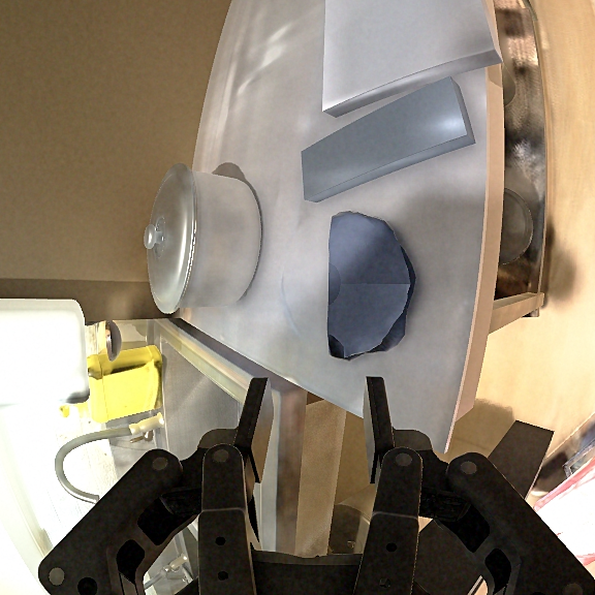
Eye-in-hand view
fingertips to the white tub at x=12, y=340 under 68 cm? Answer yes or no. yes
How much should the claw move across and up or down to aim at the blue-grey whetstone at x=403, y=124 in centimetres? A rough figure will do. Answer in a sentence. Aligning the claw with the blue-grey whetstone in the gripper's frame takes 6 cm right and 11 cm up.
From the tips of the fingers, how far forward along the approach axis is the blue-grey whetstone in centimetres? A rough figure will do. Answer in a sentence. The forward offset of the blue-grey whetstone from the gripper's fingertips along the gripper's pointing direction is 14 cm.
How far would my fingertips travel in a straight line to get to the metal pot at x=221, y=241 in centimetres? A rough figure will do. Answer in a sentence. The metal pot at x=221, y=241 is located 24 cm from the end effector's fingertips.
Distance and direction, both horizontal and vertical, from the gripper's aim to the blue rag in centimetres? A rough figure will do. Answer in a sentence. Aligning the claw with the blue rag in the gripper's frame takes 3 cm right and 0 cm up.
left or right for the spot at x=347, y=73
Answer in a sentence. From the hand's current position, the spot at x=347, y=73 is to the right.
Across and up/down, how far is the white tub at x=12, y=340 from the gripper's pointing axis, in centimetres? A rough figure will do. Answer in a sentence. The alignment correction needed for the white tub at x=12, y=340 in the end effector's frame is 39 cm left and 7 cm down.
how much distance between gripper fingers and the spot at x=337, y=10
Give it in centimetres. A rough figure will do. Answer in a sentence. Right now, the spot at x=337, y=10 is 35 cm from the gripper tips.
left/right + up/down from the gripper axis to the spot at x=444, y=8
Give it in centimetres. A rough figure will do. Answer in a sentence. To point right at the spot at x=444, y=8, I need to shift 9 cm right and 22 cm up.
